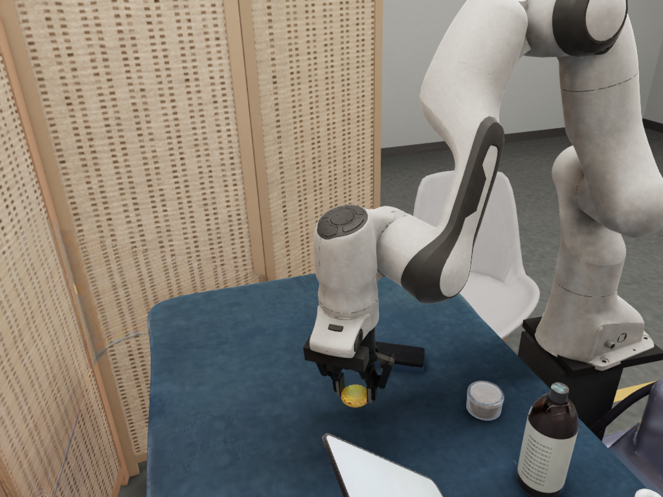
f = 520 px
Comparing how far the small clear jar at (480, 412) and the surface at (129, 206) are from the camera, the farther is the surface at (129, 206).
From the look of it, the yellow round lid at (351, 398) is 87.0 centimetres from the camera.
The distance from the camera to the surface at (258, 340) is 111.3 centimetres.
The yellow round lid at (351, 398) and the small clear jar at (480, 412) are 22.4 centimetres apart.
The surface at (258, 340) and the bottle at (538, 478) are 60.0 centimetres apart.
Given the bottle at (538, 478) and the surface at (26, 130), the farther one from the lens is the surface at (26, 130).
The straight-line distance between the surface at (26, 130) and the surface at (627, 450) is 141.1 centimetres.
From where the picture was taken, the surface at (627, 450) is about 101.0 centimetres away.
